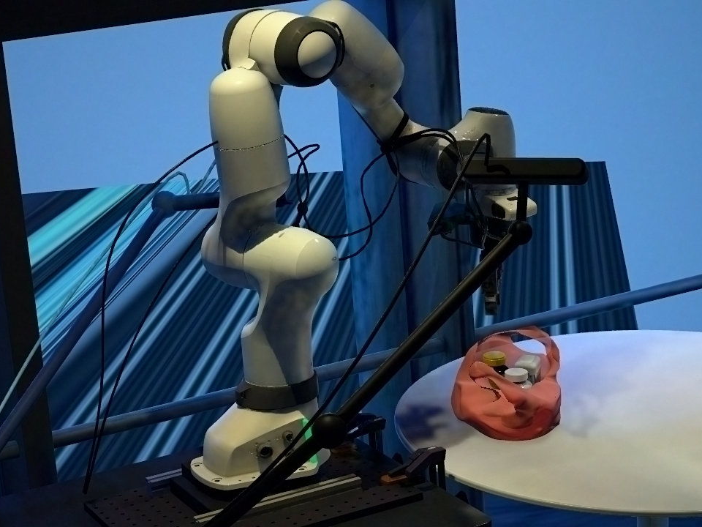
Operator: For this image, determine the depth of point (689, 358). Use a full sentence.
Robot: From where the picture was taken, point (689, 358) is about 3.31 meters away.
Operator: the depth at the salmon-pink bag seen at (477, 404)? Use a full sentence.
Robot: The depth at the salmon-pink bag seen at (477, 404) is 2.96 meters.
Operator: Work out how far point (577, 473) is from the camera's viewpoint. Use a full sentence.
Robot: Point (577, 473) has a depth from the camera of 2.79 meters.
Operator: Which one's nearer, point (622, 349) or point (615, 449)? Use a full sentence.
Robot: Of point (622, 349) and point (615, 449), the camera is closer to point (615, 449).
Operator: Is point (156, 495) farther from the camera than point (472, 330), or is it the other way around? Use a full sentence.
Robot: Checking point (156, 495) against point (472, 330), the farther from the camera turns out to be point (472, 330).
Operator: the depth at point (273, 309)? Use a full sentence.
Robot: In camera coordinates, point (273, 309) has a depth of 2.67 meters.
